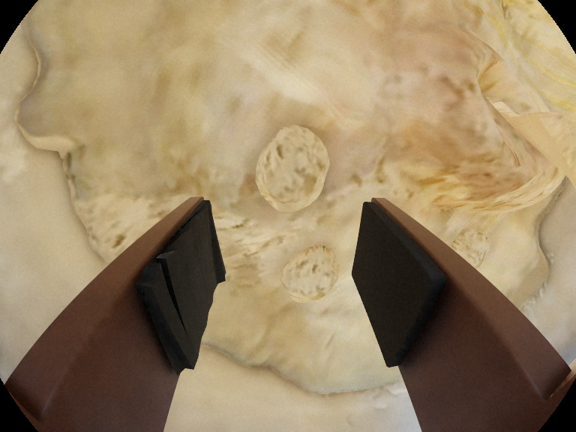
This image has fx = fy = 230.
deeper object, the surface at (539,252) vs the surface at (258,19): the surface at (539,252)
the surface at (394,361) to the surface at (257,225) dist: 9 cm
distance camera to the surface at (215,191): 11 cm
